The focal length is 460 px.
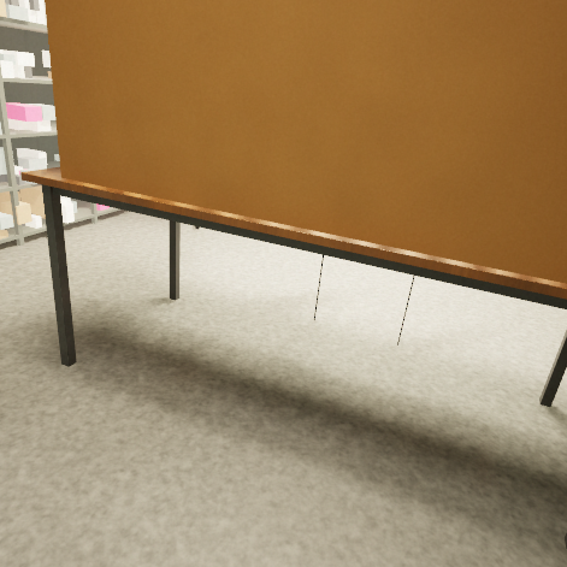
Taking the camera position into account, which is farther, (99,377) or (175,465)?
(99,377)

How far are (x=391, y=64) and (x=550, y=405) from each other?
1.547 metres

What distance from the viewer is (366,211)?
3.823 feet

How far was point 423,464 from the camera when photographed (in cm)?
152.0

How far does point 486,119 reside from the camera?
1.000m

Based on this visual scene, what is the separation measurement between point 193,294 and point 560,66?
6.508ft

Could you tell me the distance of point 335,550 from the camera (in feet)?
3.942

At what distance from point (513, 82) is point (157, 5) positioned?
881mm

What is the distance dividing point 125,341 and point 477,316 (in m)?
1.896

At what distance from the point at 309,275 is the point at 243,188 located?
5.667 feet

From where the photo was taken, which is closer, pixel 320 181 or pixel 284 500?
pixel 320 181

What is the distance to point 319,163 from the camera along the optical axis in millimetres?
1170

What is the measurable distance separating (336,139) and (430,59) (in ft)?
0.864

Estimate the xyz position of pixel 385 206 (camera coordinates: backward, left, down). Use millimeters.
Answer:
(-1143, -252, -189)

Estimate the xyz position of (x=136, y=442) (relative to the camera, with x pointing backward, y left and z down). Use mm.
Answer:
(-1488, 471, 510)

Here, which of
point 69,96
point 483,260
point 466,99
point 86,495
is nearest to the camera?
point 466,99

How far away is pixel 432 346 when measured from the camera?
2.262 meters

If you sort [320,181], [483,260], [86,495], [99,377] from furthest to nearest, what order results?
[99,377] → [86,495] → [320,181] → [483,260]

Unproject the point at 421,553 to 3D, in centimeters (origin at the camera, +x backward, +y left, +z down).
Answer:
(-121.8, -36.7, 71.4)

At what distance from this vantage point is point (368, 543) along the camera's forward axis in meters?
1.230

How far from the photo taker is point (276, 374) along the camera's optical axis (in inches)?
75.15

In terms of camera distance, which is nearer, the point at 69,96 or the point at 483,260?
the point at 483,260

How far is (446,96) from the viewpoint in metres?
1.015
